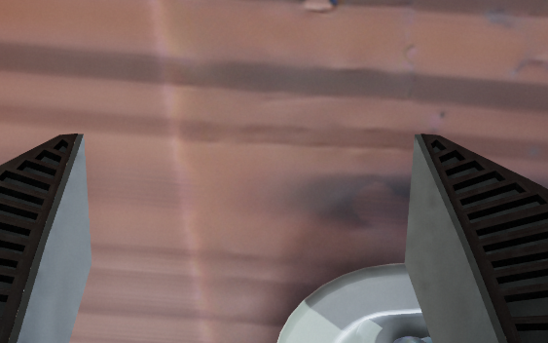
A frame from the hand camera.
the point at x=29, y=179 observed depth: 165 millimetres
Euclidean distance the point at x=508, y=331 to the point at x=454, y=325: 25 millimetres
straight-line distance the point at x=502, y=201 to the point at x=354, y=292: 90 millimetres
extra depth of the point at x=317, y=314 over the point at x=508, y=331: 118 millimetres
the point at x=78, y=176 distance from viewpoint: 175 millimetres
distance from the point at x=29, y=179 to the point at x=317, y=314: 103 millimetres
